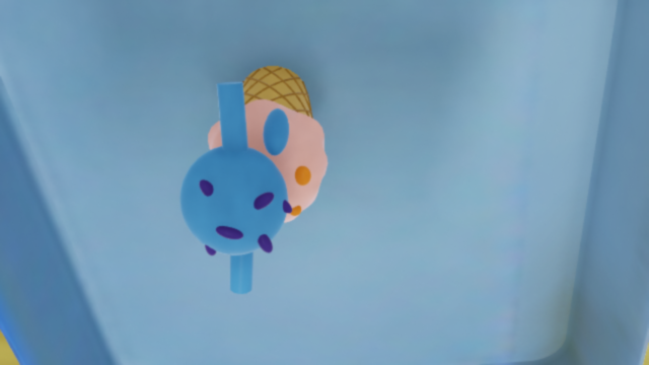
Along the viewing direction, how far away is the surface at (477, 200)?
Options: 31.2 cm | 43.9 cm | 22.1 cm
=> 22.1 cm
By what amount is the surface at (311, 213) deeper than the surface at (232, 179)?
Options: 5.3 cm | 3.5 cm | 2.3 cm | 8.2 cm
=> 8.2 cm
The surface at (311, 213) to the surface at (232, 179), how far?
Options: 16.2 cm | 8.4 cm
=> 8.4 cm
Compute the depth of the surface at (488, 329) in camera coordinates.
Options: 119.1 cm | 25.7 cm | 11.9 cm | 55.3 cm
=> 25.7 cm
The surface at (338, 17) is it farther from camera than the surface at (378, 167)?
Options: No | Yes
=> No
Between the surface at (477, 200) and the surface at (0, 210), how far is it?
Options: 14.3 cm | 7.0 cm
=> 14.3 cm
